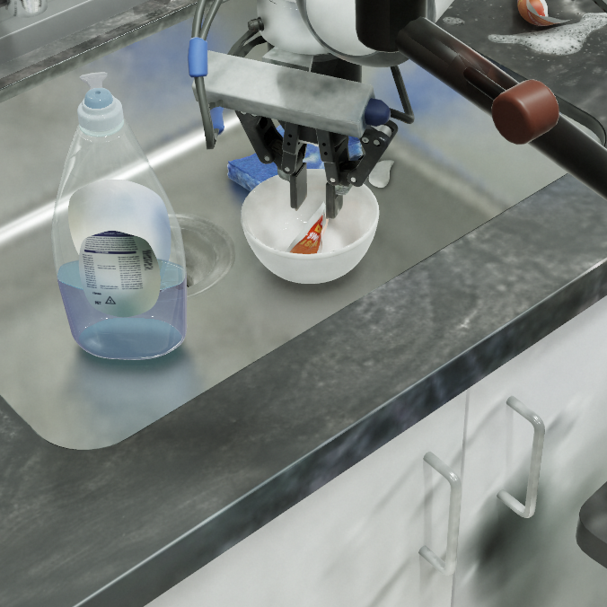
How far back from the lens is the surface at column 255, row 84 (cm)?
111.0 cm

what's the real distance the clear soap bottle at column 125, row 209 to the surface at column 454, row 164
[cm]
37.7 cm

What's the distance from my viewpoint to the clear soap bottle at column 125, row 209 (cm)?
112.3 cm

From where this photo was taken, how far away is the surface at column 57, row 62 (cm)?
128.4 cm

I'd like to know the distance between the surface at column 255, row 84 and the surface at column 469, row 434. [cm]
30.0 cm

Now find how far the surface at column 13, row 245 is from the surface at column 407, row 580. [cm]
46.0 cm

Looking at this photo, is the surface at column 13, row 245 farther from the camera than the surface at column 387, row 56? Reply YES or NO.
YES

